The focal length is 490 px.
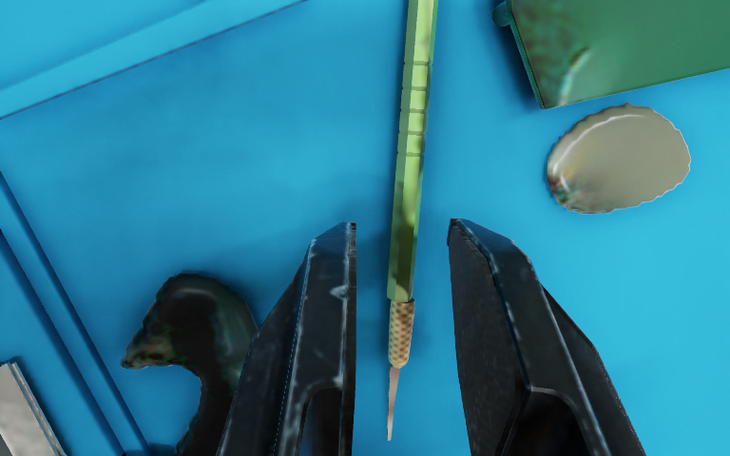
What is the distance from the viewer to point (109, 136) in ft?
0.376

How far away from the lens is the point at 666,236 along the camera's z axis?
0.439 feet

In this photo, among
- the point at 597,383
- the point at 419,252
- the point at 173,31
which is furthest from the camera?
the point at 419,252

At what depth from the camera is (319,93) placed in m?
0.117

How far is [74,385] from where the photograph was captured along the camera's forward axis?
12.1cm

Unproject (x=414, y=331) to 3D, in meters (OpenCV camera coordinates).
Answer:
(0.013, 0.028, 0.133)

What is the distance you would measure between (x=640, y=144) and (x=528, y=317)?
8.1 centimetres

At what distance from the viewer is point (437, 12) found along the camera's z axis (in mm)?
115

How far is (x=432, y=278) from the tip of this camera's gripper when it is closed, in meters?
0.028

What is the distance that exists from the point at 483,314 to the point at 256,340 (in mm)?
34

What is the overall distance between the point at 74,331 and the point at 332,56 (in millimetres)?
92

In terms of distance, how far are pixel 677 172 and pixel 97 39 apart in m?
0.144

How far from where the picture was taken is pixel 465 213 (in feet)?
0.416

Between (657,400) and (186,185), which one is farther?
(657,400)

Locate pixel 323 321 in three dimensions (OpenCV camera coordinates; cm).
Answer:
(-0.5, 1.2, 6.5)

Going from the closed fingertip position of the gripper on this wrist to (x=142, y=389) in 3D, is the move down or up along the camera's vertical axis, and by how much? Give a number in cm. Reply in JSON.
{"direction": "down", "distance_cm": 4.3}

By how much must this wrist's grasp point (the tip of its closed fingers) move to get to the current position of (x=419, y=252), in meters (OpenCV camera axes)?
(0.006, 0.007, 0.020)

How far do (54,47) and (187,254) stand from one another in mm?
55

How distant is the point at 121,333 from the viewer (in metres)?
0.126

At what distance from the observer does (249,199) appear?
0.397ft

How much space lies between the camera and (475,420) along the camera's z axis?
7.7 cm

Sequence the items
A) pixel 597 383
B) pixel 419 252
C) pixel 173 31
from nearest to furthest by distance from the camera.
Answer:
pixel 597 383
pixel 173 31
pixel 419 252

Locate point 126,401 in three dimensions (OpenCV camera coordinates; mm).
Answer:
(-63, 46, 130)

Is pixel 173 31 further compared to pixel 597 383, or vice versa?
pixel 173 31

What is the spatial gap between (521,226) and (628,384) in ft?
0.197

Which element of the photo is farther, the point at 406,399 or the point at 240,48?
the point at 406,399

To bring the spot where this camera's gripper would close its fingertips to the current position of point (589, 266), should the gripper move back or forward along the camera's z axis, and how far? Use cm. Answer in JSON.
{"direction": "forward", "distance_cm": 2.5}
